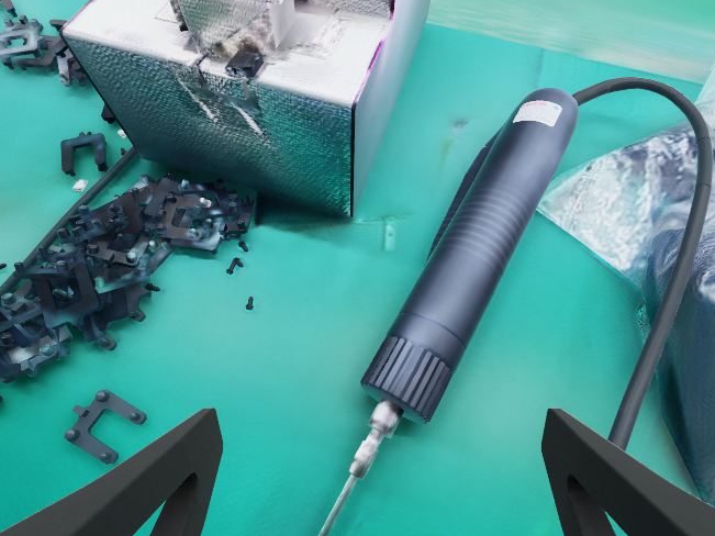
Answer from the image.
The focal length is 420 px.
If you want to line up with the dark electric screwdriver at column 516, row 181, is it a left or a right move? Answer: Right.
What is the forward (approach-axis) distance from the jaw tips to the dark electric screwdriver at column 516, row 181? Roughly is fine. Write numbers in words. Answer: Twelve centimetres.
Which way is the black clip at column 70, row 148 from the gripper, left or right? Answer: Left.
